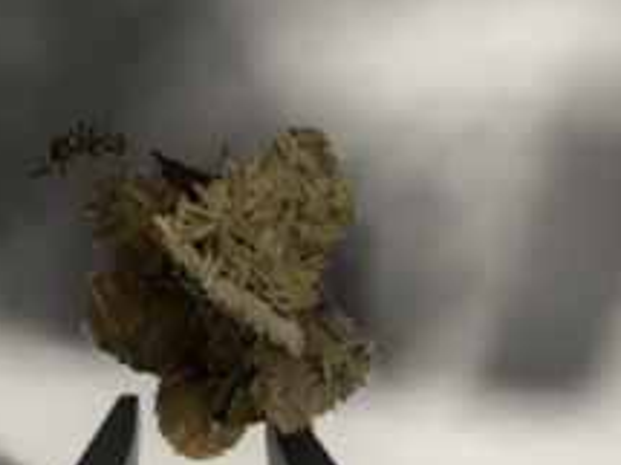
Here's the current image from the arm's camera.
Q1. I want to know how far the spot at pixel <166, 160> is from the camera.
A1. 11.8 cm from the camera.

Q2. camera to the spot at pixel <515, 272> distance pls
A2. 13.6 cm, roughly.

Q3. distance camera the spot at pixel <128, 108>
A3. It's 11.3 cm away.

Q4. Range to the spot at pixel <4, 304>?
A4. I'd estimate 13.6 cm.

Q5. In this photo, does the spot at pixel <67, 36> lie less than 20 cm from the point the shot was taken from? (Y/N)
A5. Y

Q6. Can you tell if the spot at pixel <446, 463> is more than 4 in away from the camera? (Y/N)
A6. Y

